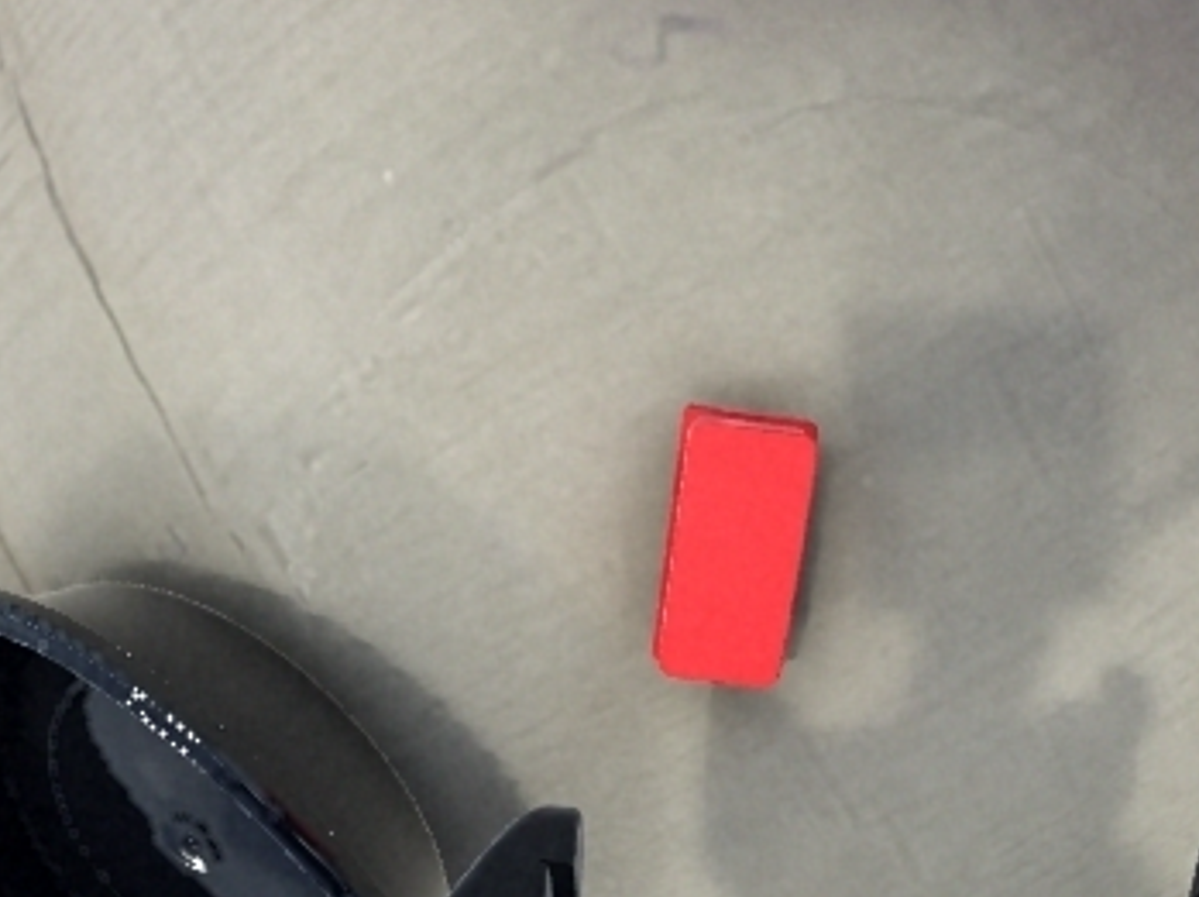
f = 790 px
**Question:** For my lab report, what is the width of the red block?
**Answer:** 1.8 cm

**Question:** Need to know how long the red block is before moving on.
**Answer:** 3.9 cm

